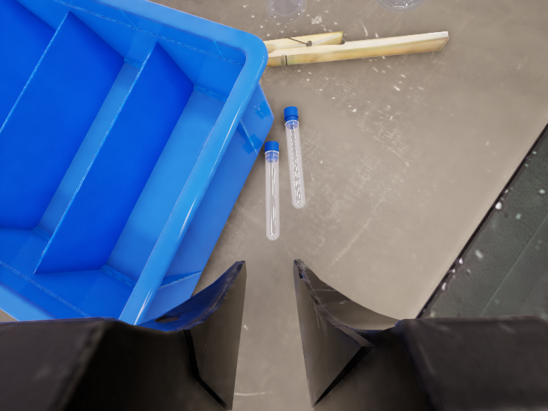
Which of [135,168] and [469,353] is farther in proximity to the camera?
[135,168]

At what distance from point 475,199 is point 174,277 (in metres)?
0.237

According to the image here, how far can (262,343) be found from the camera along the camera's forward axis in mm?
192

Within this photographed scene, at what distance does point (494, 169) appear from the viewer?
189 mm

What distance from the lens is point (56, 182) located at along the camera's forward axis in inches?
8.70

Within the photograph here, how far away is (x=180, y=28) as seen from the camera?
0.461 feet

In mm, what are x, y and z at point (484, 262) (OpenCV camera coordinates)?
(160, 43, 178)

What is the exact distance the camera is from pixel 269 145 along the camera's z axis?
0.201 metres

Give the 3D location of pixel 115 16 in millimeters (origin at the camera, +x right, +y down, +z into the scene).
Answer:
(-108, -129, 160)

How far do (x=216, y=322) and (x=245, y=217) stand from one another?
132mm

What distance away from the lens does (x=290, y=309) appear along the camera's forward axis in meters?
0.193

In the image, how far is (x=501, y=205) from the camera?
0.182 meters

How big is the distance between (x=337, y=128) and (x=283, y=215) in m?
0.092

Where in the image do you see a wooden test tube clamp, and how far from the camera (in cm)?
[364, 48], 20.4 cm

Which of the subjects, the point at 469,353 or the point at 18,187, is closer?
the point at 469,353

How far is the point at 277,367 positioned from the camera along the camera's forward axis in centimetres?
18.8

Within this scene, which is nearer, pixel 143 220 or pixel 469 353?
pixel 469 353

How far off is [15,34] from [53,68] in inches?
3.40
